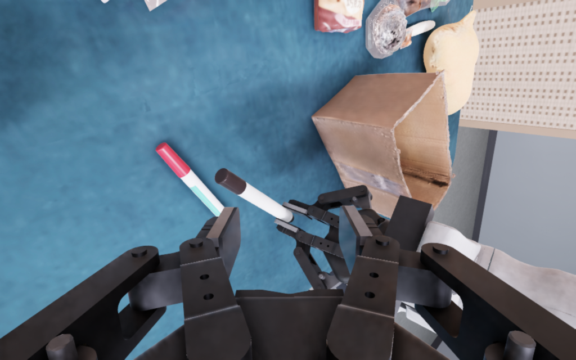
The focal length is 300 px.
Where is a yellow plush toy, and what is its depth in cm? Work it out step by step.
Position in the image: (445, 44)
Edge pixels: (451, 23), (451, 114)
Size in pixels = 114 - 23 = 91 px
Actual size: about 18.9 cm
Depth = focal length * actual size / size in pixels = 300 * 18.9 / 91 = 62.3 cm
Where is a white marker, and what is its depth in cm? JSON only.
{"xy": [203, 191], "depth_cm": 38.2}
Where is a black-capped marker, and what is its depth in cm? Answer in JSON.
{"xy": [258, 201], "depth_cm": 32.6}
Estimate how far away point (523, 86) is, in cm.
110.0
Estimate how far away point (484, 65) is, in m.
1.156
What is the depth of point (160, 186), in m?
0.361
